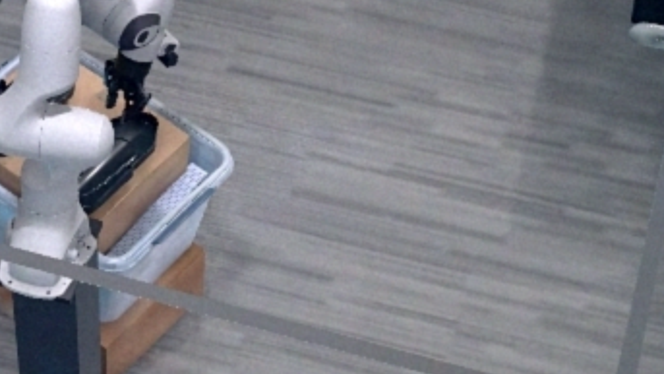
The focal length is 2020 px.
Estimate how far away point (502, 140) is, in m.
5.30
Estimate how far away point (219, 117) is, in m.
5.33
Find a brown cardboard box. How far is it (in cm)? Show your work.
Pixel: (150, 188)
Opposite edges: (107, 249), (173, 124)
Span in pixels = √((173 - 107)² + (249 - 124)²) = 141 px
Actual span ≈ 32.2 cm
Depth = focal length × actual span / span in pixels = 2020 × 32.2 / 141 = 461.3 cm
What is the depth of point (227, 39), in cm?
548.6
